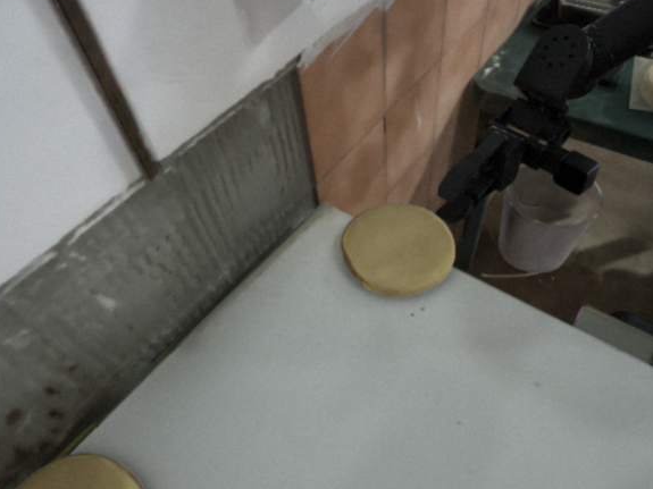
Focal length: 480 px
depth of the spot at (530, 177):
60.6 in
the spot at (69, 486) observed depth:
18.7 in
the yellow dough disc at (381, 258) depth value:
24.3 in
measured distance the spot at (518, 118) to the yellow dough disc at (381, 258):
13.9 in
the spot at (583, 67) or the spot at (31, 479) farther away:
The spot at (583, 67)
the spot at (540, 67) depth (from camera):
27.3 in
camera-to-spot at (546, 129) distance:
29.1 in
